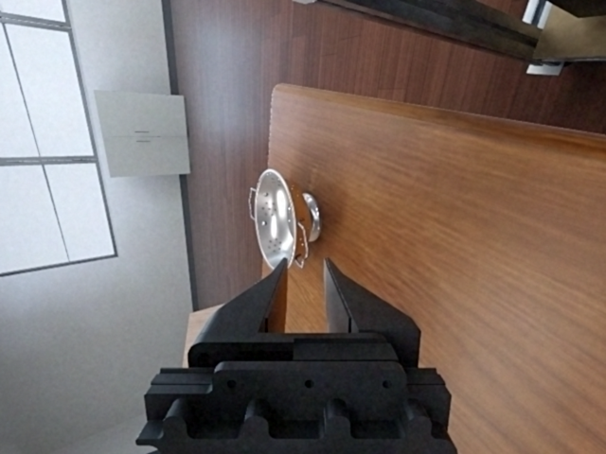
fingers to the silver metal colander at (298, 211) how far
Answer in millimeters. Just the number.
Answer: 79
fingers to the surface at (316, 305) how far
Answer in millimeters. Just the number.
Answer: 148
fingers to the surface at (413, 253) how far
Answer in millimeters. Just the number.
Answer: 72
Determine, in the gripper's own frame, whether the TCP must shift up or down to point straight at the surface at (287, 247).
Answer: down
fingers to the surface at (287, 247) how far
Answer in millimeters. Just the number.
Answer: 133
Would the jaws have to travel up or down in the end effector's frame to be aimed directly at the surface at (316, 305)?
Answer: down
